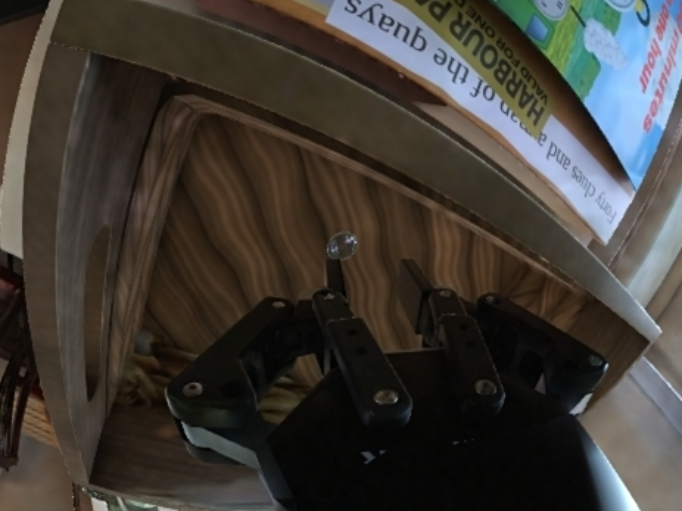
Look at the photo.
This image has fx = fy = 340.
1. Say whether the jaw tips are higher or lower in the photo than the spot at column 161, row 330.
Higher
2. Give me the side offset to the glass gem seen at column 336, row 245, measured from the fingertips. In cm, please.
Left: 1.5 centimetres
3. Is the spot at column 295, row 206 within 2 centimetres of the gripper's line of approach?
No
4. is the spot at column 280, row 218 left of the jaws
Yes
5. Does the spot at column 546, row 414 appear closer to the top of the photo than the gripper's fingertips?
No
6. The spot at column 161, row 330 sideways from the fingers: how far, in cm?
Left: 13.0 centimetres
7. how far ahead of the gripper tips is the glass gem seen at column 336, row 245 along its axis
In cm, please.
2.0 centimetres
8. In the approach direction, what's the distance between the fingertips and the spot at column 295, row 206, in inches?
0.9 inches
